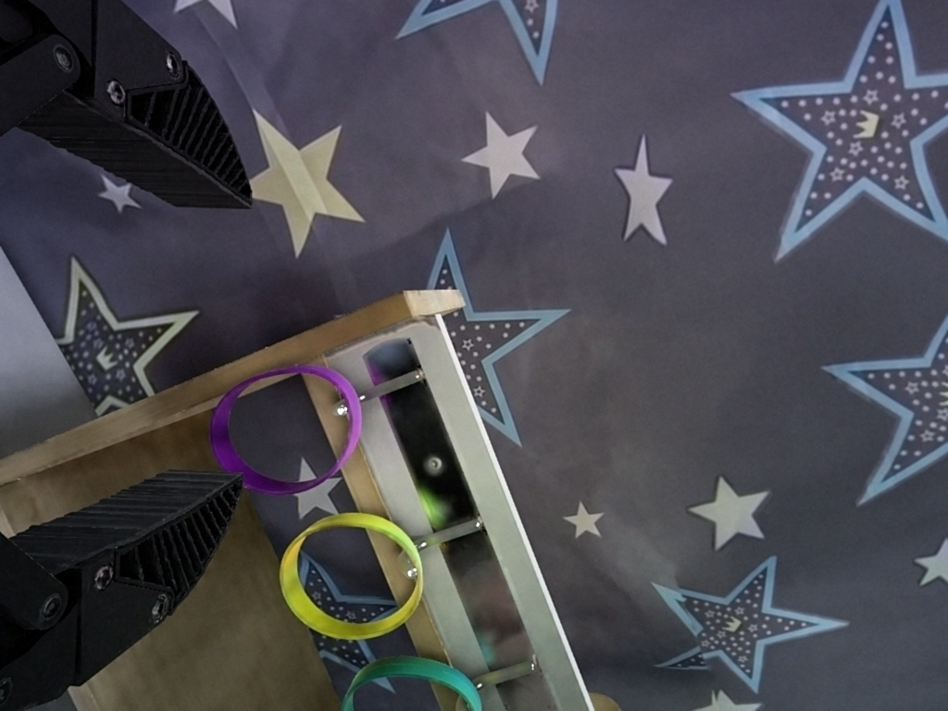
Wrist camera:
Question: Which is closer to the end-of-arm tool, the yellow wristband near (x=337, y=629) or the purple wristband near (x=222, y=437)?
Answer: The purple wristband

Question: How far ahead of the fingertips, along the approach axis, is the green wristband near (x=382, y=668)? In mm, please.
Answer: Roughly 70mm

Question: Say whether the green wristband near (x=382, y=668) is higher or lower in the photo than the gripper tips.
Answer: Lower

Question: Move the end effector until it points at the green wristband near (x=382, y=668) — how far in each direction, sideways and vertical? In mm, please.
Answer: Right: 41mm, down: 162mm

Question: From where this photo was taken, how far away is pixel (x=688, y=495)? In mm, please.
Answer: Roughly 441mm

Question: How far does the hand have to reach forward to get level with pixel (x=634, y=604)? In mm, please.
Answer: Roughly 289mm

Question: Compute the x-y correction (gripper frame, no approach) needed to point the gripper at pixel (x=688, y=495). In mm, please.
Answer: Right: 266mm, down: 128mm

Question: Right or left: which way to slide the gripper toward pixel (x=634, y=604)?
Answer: Right

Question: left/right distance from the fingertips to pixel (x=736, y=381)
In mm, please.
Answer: Right: 298mm

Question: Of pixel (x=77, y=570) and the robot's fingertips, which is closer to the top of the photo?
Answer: The robot's fingertips

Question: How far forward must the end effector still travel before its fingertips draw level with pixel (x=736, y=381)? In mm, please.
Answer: Roughly 245mm

